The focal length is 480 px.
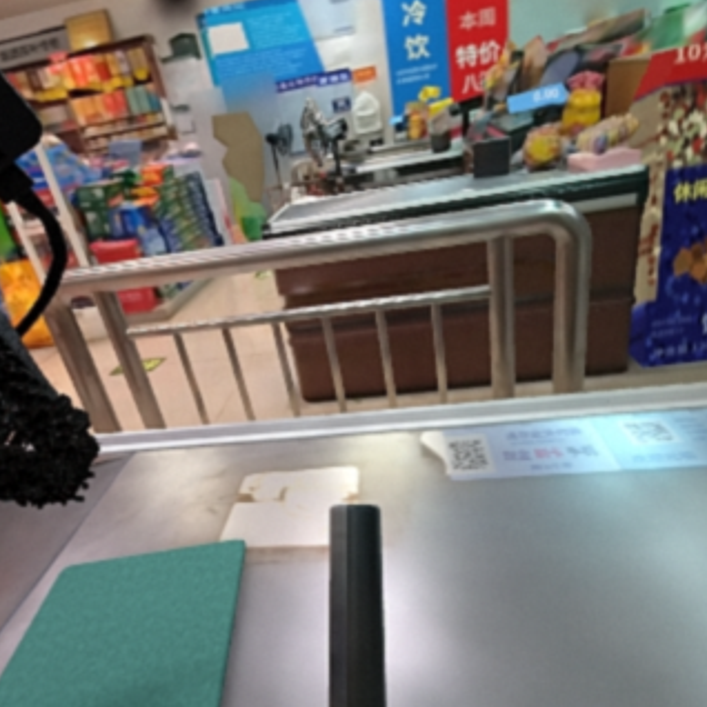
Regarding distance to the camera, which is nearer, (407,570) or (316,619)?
(316,619)

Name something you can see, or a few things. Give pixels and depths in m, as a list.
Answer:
- green mat (61, 705): 0.296 m

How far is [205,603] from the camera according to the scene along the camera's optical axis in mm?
350

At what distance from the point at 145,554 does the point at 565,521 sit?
343 millimetres

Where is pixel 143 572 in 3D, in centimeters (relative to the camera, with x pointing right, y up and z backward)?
(-17.0, -17.8, -38.5)

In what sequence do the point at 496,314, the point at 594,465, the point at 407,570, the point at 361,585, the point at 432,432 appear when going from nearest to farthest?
the point at 361,585 < the point at 407,570 < the point at 594,465 < the point at 432,432 < the point at 496,314

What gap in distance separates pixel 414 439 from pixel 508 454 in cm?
9.3

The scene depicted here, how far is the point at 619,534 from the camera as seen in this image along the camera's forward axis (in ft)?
1.198

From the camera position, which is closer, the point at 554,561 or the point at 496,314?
the point at 554,561

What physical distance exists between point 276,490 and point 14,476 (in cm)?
35.7

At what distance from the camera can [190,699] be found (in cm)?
29.0

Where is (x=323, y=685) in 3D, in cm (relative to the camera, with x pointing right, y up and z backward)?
(-1.9, -20.3, -29.4)

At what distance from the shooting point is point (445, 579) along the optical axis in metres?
0.350

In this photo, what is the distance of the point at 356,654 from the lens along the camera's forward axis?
0.085 metres

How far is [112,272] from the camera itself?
1.241 metres

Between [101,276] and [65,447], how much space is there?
50.63 inches

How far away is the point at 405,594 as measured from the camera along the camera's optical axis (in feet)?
1.125

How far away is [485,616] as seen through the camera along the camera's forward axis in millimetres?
320
